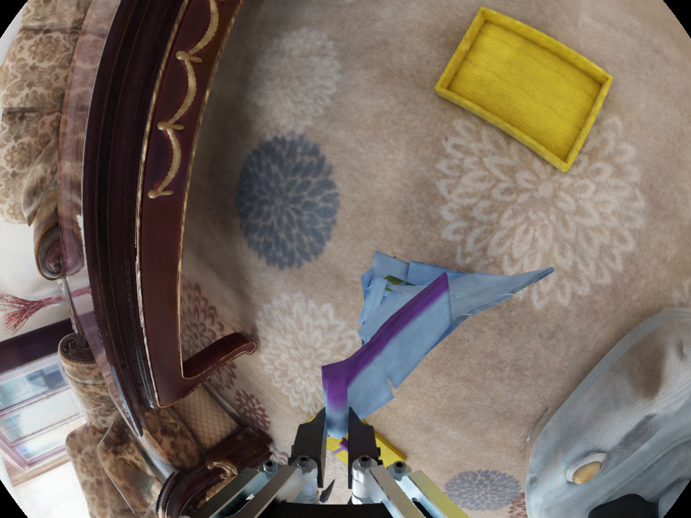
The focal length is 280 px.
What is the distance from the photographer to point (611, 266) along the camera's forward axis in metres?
0.375

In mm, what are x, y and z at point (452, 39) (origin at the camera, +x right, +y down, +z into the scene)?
(223, -458, 435)

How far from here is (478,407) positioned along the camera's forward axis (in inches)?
22.35

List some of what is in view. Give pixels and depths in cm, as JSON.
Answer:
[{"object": "box", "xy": [488, 64], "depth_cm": 41.3}]

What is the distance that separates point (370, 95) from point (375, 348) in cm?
57.2

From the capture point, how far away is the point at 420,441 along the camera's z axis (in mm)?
669

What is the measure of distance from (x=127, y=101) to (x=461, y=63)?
591 millimetres

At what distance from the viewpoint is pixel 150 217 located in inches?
15.46

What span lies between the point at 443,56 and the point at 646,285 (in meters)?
0.633

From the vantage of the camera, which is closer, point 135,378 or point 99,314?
point 99,314

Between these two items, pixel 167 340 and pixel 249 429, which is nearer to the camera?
pixel 167 340

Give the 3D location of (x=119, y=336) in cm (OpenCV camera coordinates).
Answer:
(-42.8, 14.8, 40.1)

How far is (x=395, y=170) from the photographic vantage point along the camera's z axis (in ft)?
1.862

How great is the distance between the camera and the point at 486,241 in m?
0.503

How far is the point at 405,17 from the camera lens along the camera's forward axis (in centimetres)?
46.5

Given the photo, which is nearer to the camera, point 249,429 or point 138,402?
point 138,402

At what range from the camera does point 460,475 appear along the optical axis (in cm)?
62.2

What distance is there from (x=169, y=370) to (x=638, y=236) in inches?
43.00
